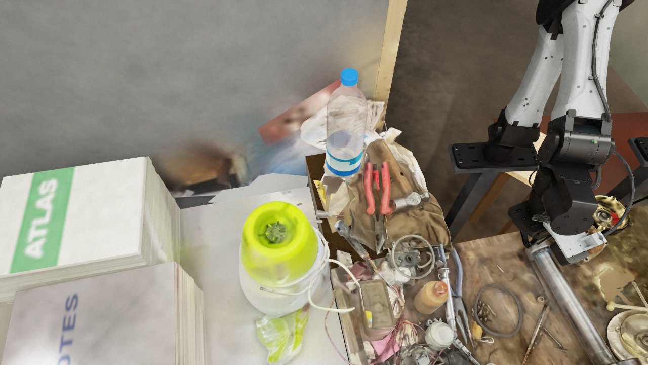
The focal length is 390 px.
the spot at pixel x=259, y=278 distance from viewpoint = 0.73 meters
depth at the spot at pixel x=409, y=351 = 0.73 meters
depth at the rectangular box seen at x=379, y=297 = 0.74 meters
